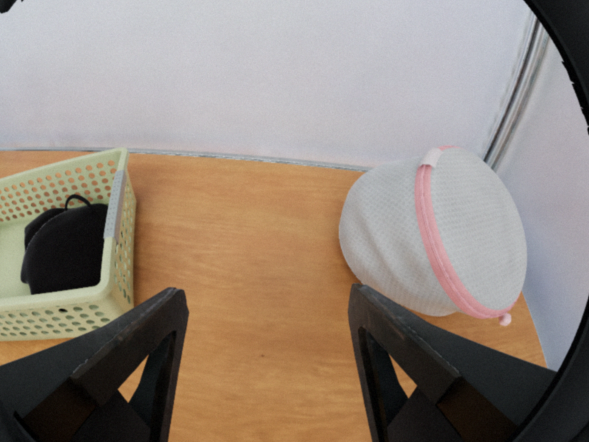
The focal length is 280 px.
The light green plastic basket at x=0, y=289 is at a depth of 20.8 centimeters.
In the depth comparison of point x=470, y=100 and point x=521, y=275, the closer one is point x=521, y=275.
The light grey laundry bag at x=394, y=226 sits 21.9 centimeters from the camera.
The camera's distance to point x=61, y=283 comes out to 21.6 centimeters.
